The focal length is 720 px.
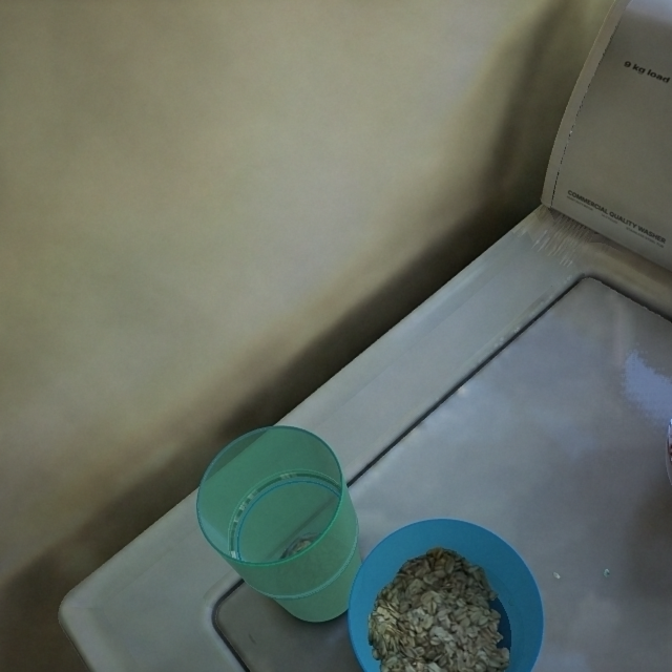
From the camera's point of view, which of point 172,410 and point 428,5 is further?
point 172,410

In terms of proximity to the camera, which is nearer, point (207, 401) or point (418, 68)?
point (418, 68)

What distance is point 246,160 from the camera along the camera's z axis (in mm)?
505

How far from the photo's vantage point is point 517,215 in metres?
0.814

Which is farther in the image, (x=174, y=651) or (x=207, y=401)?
(x=207, y=401)

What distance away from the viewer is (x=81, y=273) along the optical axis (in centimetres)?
46.6

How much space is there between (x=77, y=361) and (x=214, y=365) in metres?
0.129

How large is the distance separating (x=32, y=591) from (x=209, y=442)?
7.57 inches

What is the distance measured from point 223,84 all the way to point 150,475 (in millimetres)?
343

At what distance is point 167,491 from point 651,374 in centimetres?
43.1

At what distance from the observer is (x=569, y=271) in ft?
2.139

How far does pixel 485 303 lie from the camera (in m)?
0.645

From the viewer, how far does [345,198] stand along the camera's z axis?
23.62 inches

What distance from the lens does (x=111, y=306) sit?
497mm

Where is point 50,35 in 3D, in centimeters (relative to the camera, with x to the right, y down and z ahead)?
(-14.8, -15.6, 37.2)

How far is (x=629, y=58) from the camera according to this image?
1.924 ft

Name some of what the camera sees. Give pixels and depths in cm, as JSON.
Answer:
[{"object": "oats", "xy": [383, 641], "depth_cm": 46.0}, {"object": "green cup", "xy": [275, 490], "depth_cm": 48.4}]

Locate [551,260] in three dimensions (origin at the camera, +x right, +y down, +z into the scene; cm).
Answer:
(19.9, -6.9, 66.0)
